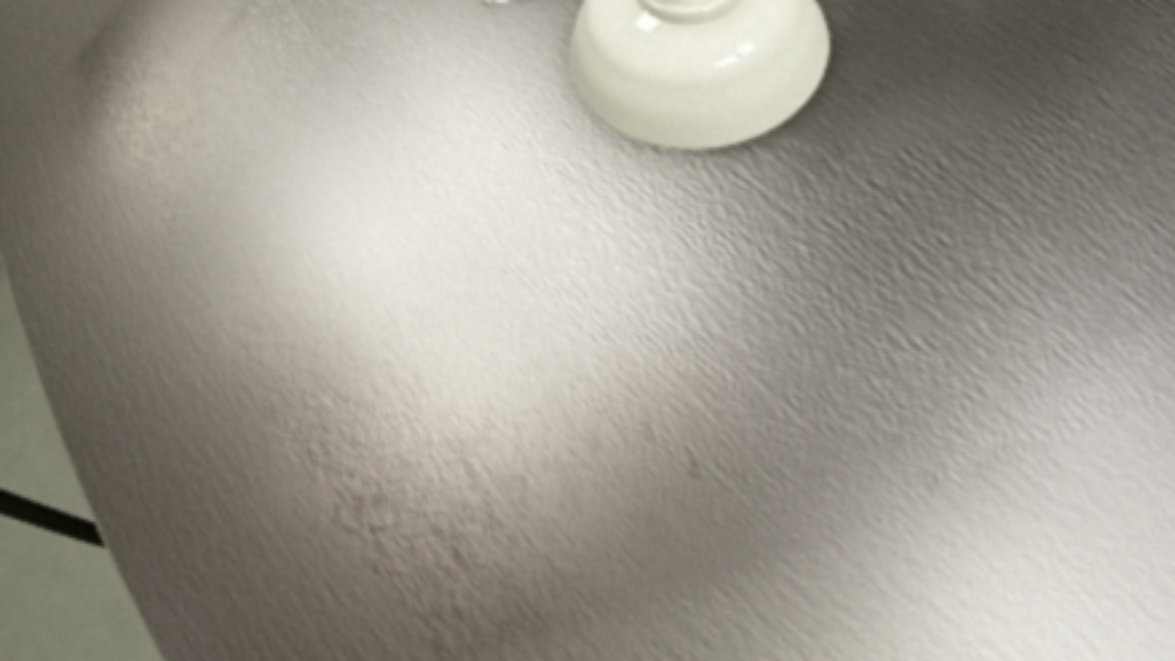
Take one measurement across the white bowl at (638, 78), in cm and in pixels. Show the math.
Real size ≈ 13.0 cm
Edges: (573, 38), (829, 38)
Size in the image = 829 − 573 = 256 px
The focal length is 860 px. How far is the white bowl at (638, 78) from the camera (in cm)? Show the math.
Depth = focal length × real size ÷ size in the image = 860 × 13.0 ÷ 256 = 43.7 cm
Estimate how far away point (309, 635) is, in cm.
32.4
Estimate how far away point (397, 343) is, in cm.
38.6
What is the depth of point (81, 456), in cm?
38.0
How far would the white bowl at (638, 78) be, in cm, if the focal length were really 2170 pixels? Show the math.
Depth = focal length × real size ÷ size in the image = 2170 × 13.0 ÷ 256 = 110.2 cm
